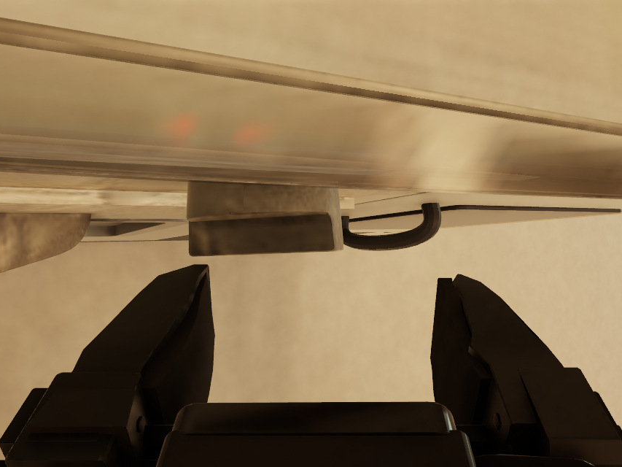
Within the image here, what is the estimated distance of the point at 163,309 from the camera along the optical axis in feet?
0.338

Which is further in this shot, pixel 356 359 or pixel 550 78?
pixel 356 359

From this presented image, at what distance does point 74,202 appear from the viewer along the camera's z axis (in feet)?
0.554

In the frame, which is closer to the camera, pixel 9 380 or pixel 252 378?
pixel 9 380

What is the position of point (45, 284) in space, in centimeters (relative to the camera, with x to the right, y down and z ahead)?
(-33.0, 6.3, 67.1)

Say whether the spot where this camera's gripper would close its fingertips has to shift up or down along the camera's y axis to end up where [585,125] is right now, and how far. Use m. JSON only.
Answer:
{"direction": "up", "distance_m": 0.028}

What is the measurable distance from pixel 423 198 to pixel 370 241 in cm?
7.1

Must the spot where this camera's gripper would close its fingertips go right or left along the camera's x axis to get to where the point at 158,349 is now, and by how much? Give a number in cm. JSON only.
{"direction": "left", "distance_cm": 3.0}

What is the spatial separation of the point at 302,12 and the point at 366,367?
87.3 centimetres

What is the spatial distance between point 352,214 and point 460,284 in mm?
220

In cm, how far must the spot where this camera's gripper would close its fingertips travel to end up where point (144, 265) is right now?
65.1

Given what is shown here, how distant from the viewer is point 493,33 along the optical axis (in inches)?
4.02

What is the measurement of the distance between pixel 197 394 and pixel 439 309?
0.053 meters

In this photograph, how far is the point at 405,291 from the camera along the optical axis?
0.959m

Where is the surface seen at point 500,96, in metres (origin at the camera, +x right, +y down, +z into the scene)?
(0.037, -0.027, 0.102)

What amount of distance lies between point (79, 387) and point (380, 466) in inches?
2.29

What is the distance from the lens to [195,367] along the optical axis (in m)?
0.103

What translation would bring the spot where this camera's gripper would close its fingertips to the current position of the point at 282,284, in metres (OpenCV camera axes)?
(-0.047, 0.065, 0.712)

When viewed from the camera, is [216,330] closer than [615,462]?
No

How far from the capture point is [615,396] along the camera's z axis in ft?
4.181

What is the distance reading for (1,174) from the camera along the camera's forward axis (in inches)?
5.44

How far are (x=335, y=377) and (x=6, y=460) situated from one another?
0.831 meters

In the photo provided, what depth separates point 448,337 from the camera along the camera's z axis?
0.331ft

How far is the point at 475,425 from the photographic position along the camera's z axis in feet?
0.282

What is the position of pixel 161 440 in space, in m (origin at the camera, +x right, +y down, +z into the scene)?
(-0.024, 0.033, 0.085)

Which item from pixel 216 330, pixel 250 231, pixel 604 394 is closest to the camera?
pixel 250 231

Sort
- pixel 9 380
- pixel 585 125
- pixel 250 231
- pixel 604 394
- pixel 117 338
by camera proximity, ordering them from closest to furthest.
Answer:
pixel 585 125 → pixel 117 338 → pixel 250 231 → pixel 9 380 → pixel 604 394
